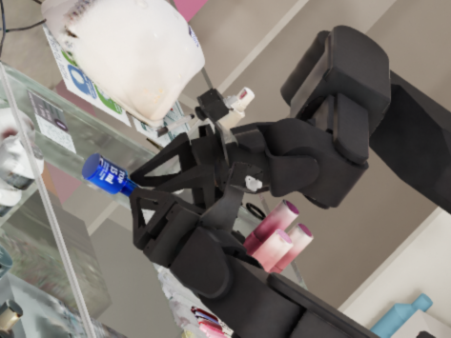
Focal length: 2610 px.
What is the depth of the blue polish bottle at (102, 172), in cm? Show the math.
Real span ≈ 5.1 cm
Edges: (84, 162), (124, 185)
Span in pixels = √((124 − 84)² + (185 − 162)²) = 46 px
Depth = focal length × real span / span in pixels = 2610 × 5.1 / 46 = 289.4 cm
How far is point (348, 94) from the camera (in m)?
3.035
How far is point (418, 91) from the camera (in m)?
3.172
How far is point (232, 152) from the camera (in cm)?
287.7
